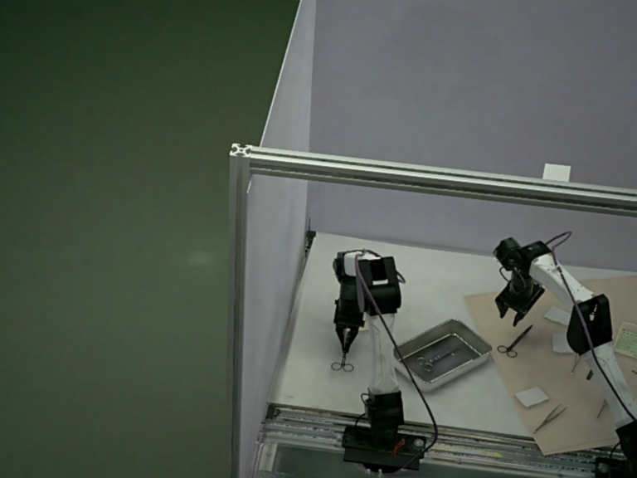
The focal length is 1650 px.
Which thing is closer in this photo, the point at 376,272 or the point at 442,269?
the point at 376,272

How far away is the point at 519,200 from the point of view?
3.209 m

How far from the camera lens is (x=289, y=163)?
322.4 centimetres

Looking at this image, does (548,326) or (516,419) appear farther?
(548,326)

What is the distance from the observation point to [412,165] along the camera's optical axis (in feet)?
10.604

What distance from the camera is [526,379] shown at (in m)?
4.231

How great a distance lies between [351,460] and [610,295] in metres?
0.975

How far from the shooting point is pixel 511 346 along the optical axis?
4.324 metres

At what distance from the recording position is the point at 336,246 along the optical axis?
4.629 m

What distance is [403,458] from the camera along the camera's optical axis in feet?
13.071

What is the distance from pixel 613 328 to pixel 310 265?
83.8cm

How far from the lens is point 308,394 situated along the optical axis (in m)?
4.153

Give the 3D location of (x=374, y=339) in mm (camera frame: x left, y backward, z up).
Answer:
(-132, -3909, -238)

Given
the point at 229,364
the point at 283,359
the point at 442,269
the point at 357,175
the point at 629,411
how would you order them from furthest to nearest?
the point at 442,269 > the point at 283,359 > the point at 629,411 > the point at 229,364 > the point at 357,175

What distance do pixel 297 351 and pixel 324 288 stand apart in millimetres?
269

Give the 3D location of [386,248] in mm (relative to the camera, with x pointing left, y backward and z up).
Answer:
(-192, -4634, -27)

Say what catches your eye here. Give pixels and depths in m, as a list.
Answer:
- silver metal tray (471, 353): 4.302 m

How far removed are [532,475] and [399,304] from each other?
0.527 meters
